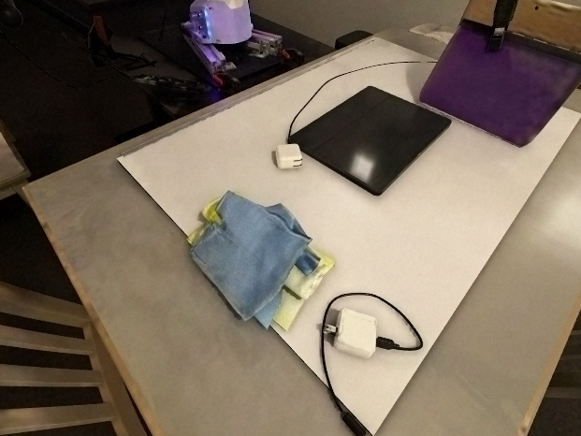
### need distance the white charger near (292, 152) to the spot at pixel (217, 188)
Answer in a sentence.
It comes to 0.154 m.

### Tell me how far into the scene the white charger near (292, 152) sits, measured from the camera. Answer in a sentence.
It's about 0.568 m away.

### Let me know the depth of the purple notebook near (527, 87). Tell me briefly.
0.634 m.

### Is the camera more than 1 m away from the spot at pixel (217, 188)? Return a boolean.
false

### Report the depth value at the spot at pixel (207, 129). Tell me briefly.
Around 0.637 m.

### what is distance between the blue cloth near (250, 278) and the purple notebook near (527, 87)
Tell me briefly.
Close to 0.679 m.

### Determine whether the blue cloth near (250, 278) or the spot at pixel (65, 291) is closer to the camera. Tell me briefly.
The blue cloth near (250, 278), it seems.

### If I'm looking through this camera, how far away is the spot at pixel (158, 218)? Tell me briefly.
Roughly 0.499 m.

